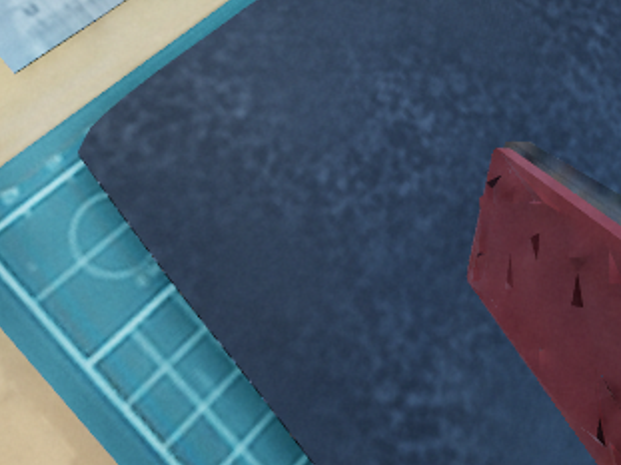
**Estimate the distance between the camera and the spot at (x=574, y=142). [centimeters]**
13.6 centimeters.

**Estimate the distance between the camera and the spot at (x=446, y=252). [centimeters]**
12.1 centimeters.

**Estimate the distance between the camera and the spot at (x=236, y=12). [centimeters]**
12.1 centimeters.

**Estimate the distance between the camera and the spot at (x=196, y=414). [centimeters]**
10.6 centimeters.

